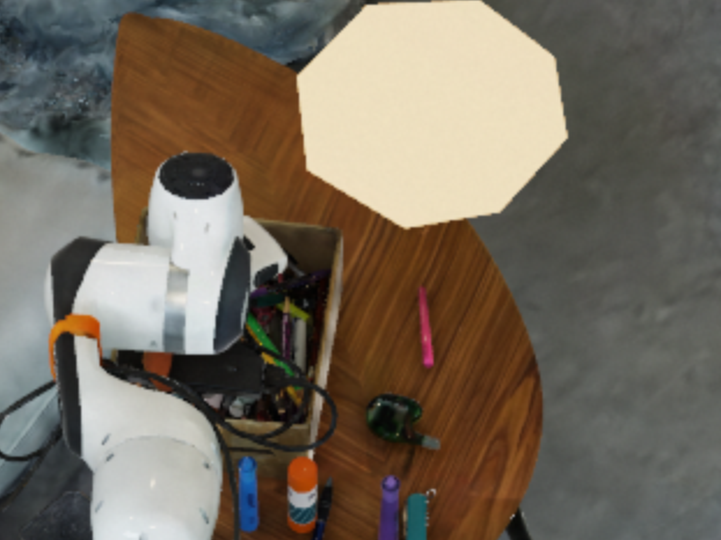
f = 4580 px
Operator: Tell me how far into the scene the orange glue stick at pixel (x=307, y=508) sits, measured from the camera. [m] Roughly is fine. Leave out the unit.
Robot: 4.4
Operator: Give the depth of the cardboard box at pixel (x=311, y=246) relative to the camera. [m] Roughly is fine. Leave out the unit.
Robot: 4.5
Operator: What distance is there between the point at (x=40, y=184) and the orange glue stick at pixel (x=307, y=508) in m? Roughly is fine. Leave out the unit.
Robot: 0.7
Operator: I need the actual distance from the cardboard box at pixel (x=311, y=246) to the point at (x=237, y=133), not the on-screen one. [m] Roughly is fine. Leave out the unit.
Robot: 0.2
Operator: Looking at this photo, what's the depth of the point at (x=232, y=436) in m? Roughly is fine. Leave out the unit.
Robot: 4.4
